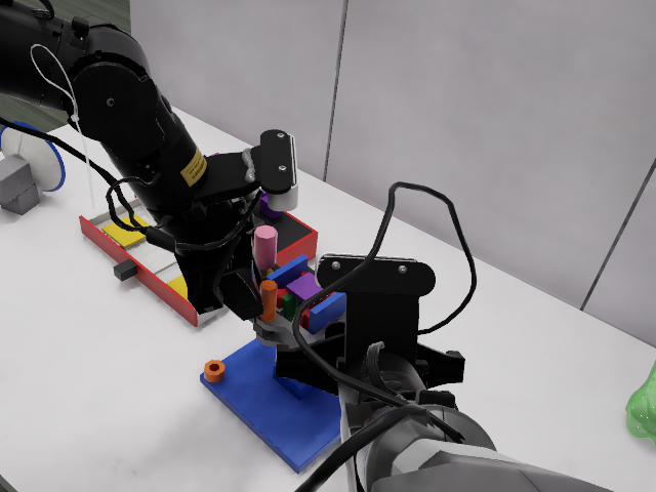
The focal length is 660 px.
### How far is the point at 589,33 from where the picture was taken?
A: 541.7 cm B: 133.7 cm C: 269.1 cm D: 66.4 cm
D

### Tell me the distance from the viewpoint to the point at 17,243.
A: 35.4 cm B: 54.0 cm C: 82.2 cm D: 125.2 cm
C

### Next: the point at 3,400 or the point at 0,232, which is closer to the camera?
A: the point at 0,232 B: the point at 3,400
B

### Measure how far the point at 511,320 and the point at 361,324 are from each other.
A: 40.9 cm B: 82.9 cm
A

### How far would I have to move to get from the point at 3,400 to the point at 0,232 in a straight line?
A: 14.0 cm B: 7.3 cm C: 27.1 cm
C

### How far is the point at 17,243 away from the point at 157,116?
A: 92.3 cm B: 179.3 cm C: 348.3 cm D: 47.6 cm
D

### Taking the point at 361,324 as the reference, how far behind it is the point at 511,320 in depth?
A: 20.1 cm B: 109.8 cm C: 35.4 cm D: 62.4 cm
C

